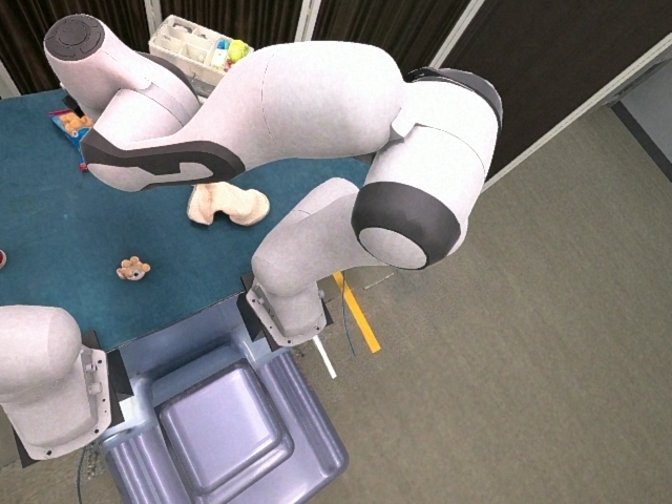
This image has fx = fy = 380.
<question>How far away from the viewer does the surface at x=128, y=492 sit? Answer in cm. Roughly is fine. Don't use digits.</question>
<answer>One hundred one centimetres.</answer>
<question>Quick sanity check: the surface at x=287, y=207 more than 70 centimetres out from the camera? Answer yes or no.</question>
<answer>Yes.</answer>
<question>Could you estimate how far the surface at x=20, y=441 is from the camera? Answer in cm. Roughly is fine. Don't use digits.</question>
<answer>Seventy-one centimetres.</answer>
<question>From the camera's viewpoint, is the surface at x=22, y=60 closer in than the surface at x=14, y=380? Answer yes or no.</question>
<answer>No.</answer>
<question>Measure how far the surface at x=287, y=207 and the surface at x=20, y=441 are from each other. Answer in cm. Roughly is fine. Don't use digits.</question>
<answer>Seventy-six centimetres.</answer>
